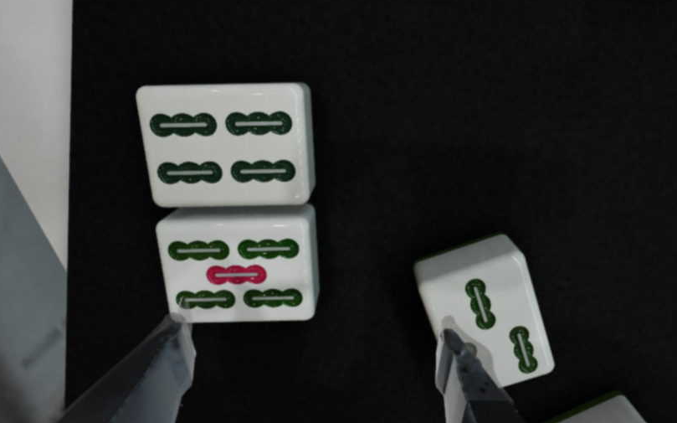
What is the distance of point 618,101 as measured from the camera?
138 millimetres

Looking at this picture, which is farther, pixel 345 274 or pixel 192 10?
pixel 345 274

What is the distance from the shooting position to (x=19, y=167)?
0.529ft

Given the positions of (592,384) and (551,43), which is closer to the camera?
(551,43)

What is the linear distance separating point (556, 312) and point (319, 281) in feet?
0.279

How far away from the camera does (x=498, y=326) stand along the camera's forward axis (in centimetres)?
13.8

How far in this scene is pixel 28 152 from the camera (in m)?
0.160

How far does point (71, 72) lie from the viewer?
0.483ft

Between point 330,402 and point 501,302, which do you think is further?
point 330,402

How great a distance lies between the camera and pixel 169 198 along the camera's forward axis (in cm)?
13.2

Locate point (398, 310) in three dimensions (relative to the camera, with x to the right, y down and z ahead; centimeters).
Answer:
(2.2, 3.5, 16.3)

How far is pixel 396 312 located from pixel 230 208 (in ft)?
0.221

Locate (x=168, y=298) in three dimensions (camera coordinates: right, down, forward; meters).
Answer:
(-0.050, 0.026, 0.142)

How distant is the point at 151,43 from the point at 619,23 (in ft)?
0.455

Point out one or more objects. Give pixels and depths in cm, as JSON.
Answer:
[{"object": "white mahjong tile", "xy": [243, 164], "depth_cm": 12.9}]

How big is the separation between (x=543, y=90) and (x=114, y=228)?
5.73 inches

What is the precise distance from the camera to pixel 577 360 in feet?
0.539

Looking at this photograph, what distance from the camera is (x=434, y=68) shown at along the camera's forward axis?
0.457ft
